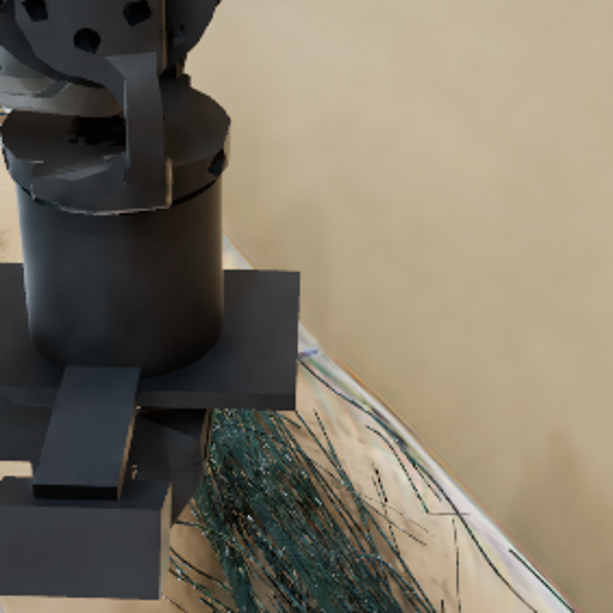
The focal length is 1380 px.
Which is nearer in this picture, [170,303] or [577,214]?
[170,303]

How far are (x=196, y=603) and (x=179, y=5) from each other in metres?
0.230

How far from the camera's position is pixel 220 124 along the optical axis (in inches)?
14.87

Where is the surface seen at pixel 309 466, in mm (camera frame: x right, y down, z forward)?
(1, 61, 529)

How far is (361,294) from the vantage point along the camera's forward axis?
56.1 centimetres

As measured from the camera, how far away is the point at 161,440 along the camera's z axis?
398 millimetres

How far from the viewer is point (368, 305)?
558mm

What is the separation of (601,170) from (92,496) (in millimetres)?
189

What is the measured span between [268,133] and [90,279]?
25.2 centimetres

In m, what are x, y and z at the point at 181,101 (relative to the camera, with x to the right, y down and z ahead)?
(-0.035, -0.058, 0.390)

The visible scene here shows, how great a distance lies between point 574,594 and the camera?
1.584ft

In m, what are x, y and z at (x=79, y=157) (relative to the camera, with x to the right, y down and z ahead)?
(-0.059, -0.039, 0.359)

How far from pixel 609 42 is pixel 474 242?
10.2 cm

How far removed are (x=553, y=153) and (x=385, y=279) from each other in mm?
120

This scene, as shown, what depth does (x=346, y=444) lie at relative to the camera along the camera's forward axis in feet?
1.807

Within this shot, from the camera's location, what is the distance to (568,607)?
19.07 inches

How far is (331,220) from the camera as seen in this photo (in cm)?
57.0

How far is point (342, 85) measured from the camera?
540 mm

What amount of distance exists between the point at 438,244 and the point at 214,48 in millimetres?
197
